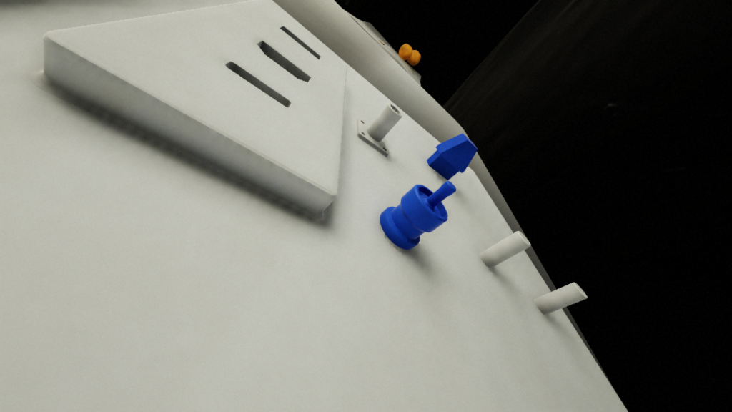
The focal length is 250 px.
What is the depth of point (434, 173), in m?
0.150
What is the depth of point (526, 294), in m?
0.121
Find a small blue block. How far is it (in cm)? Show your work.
Location: (448, 162)
Endpoints: (438, 172), (468, 138)
Size in the image = √((468 - 438)² + (172 - 138)²) = 45 px
Physical size ≈ 2.6 cm
Depth = focal length · physical size / size in the image = 250 · 2.6 / 45 = 14.4 cm
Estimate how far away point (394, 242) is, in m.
0.072
